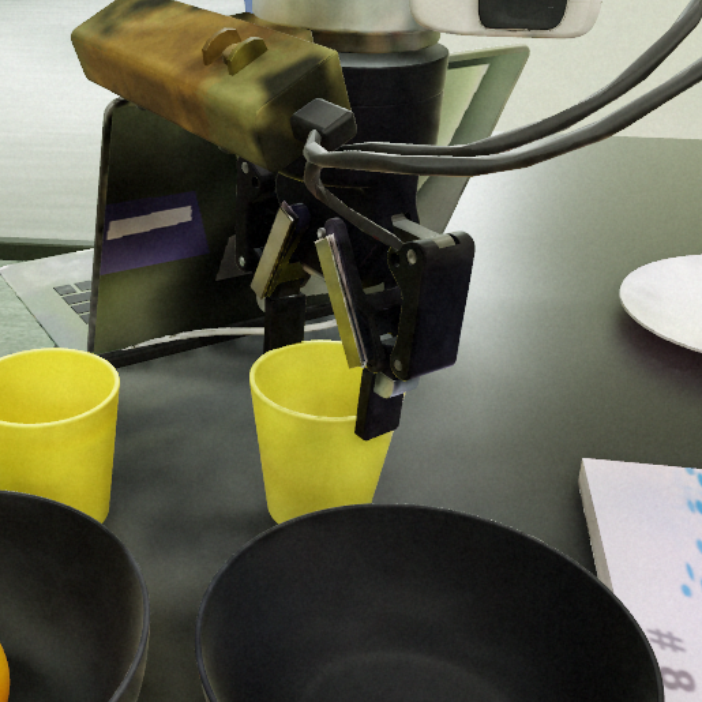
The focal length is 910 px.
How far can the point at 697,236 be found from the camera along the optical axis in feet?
3.020

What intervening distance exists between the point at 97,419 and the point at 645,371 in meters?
0.411

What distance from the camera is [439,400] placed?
0.628m

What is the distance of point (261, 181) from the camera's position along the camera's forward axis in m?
0.447

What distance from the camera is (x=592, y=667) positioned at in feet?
1.237

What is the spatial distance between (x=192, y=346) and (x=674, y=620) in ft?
1.215

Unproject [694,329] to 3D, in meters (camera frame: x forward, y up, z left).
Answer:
(0.734, 0.012, -0.253)

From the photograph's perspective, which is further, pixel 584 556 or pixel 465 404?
pixel 465 404

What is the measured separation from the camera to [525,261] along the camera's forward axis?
0.848 meters

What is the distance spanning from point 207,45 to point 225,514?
27.4 centimetres

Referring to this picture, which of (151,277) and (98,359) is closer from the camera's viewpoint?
(98,359)

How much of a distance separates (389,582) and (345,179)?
183 millimetres

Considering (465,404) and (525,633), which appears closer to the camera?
(525,633)

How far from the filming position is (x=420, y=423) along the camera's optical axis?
0.600m

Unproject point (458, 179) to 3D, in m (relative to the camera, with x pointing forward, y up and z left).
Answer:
(0.683, 0.119, -0.073)

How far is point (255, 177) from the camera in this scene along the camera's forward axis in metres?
0.453

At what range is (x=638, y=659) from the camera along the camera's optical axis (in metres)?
0.353
